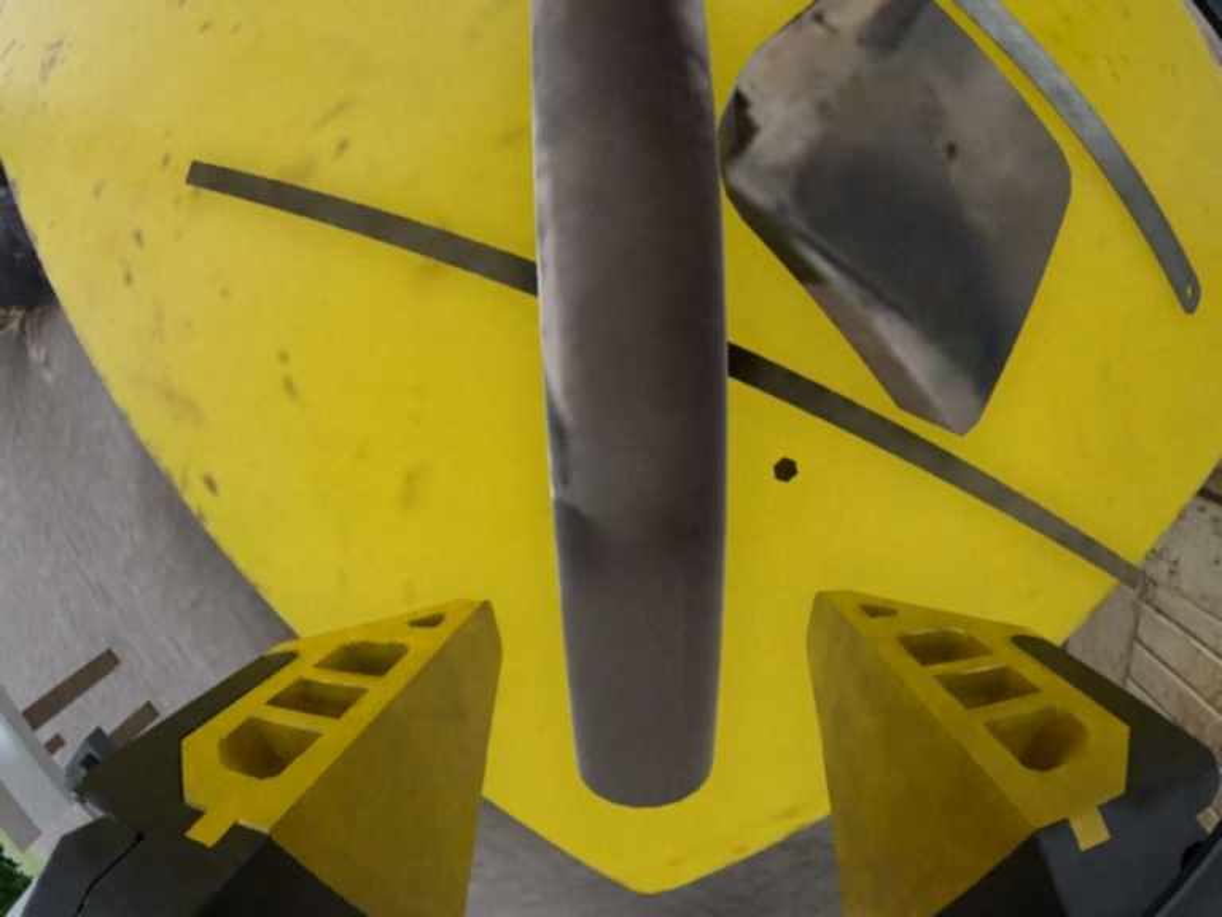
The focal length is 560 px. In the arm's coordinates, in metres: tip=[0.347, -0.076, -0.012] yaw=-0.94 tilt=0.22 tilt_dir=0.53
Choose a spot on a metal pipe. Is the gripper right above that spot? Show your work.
Metal pipe: at (627, 284)
Spot straight below the gripper: (651, 568)
Offset right in the image ≈ -0.002 m
Offset up in the image ≈ 0.056 m
Image right, in the arm's axes = (cos(yaw), sin(yaw)) = (cos(-0.94), sin(-0.94)) = (0.590, -0.808)
Image up, in the arm's axes = (-sin(yaw), cos(yaw)) = (0.808, 0.590)
Move = offset right × image right + offset up × image up = -0.002 × (0.590, -0.808) + 0.056 × (0.808, 0.590) = (0.044, 0.035) m
Target = tip + move = (0.347, -0.076) + (0.044, 0.035) = (0.391, -0.041) m
Length of the move = √(0.044² + 0.035²) = 0.056 m
Lined up (within 0.02 m)? 0.056 ≥ 0.02, so no
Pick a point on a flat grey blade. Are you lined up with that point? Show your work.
Flat grey blade: at (1113, 167)
Spot straight below the gripper: (651, 568)
Offset right in the image ≈ 0.123 m
Offset up in the image ≈ 0.094 m
Image right, in the arm's axes = (cos(yaw), sin(yaw)) = (cos(-0.94), sin(-0.94)) = (0.590, -0.808)
Image up, in the arm's axes = (-sin(yaw), cos(yaw)) = (0.808, 0.590)
Move = offset right × image right + offset up × image up = 0.123 × (0.590, -0.808) + 0.094 × (0.808, 0.590) = (0.149, -0.044) m
Target = tip + move = (0.347, -0.076) + (0.149, -0.044) = (0.496, -0.120) m
Length of the move = √(0.149² + (-0.044)²) = 0.155 m
Lined up (within 0.02 m)? 0.155 ≥ 0.02, so no
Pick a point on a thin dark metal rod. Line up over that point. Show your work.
Thin dark metal rod: at (1079, 545)
Spot straight below the gripper: (651, 568)
Offset right in the image ≈ 0.117 m
Offset up in the image ≈ -0.005 m, after correcting for the viewing angle (in raw pixels, the point is above the landing spot)
Image right, in the arm's axes = (cos(yaw), sin(yaw)) = (cos(-0.94), sin(-0.94)) = (0.590, -0.808)
Image up, in the arm's axes = (-sin(yaw), cos(yaw)) = (0.808, 0.590)
Move = offset right × image right + offset up × image up = 0.117 × (0.590, -0.808) + (-0.005) × (0.808, 0.590) = (0.065, -0.097) m
Target = tip + move = (0.347, -0.076) + (0.065, -0.097) = (0.412, -0.173) m
Length of the move = √(0.065² + (-0.097)²) = 0.117 m
Lined up before moving (within 0.02 m)? 0.117 ≥ 0.02, so no
